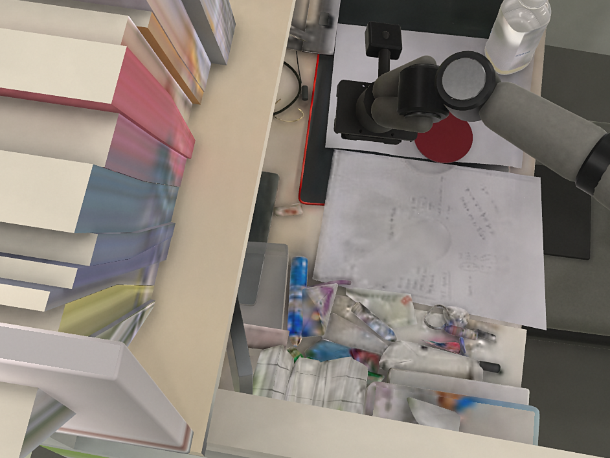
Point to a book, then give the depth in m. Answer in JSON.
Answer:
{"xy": [91, 87], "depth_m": 0.497}

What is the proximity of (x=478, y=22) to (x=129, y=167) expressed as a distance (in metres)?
0.945

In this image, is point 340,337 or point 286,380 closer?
point 286,380

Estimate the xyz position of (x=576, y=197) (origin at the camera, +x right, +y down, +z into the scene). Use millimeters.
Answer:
(566, -65, 1868)

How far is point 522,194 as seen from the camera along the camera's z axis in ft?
4.231

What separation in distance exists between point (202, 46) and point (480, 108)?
1.081ft

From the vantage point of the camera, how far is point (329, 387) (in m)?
1.112

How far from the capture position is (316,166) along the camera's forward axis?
1.301m

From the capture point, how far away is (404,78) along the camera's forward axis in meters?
0.982

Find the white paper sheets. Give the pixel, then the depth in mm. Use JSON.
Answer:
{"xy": [459, 242], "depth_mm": 1263}

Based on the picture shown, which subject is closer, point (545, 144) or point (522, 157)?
point (545, 144)

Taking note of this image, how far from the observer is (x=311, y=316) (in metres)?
1.194

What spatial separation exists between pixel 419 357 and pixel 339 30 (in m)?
0.525

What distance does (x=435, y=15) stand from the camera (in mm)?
1393

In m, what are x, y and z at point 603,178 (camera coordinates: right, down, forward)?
(0.288, -0.049, 0.865)

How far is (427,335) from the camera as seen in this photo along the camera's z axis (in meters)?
1.217

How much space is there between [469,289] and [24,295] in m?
0.869

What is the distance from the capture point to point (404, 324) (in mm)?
1218

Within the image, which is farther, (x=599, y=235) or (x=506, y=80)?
(x=599, y=235)
